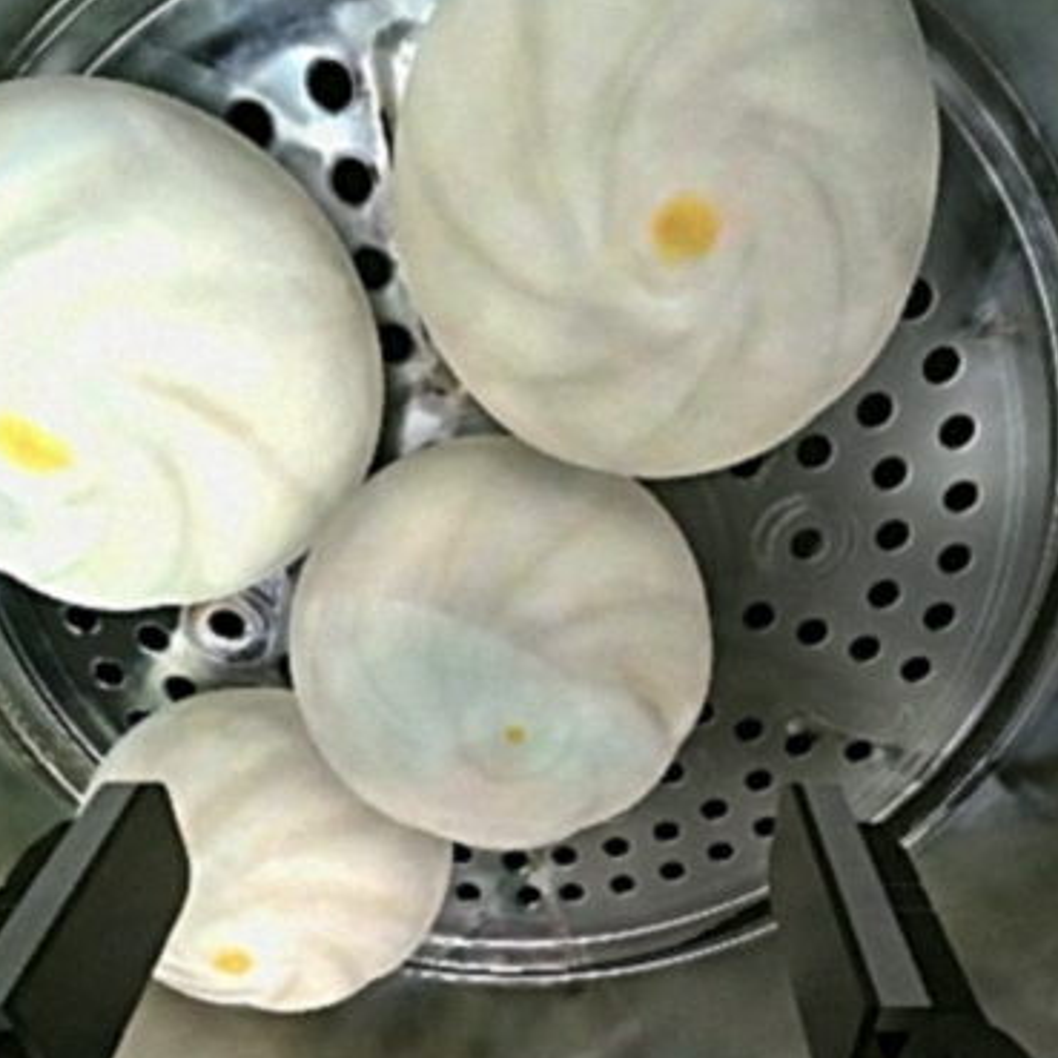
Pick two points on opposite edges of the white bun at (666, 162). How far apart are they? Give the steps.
Actual size ≈ 7.1 cm
Edge pixels: (401, 96), (928, 228)
Size in the image = √((928 - 401)² + (228 - 96)²) = 543 px
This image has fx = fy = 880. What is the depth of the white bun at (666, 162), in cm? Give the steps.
Distance = focal length · actual size / size in the image = 880 · 7.1 / 543 = 11.5 cm
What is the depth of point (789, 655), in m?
0.196
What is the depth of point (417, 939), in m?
0.195
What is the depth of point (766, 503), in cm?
17.7
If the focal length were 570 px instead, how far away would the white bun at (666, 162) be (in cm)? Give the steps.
Distance = focal length · actual size / size in the image = 570 · 7.1 / 543 = 7.5 cm
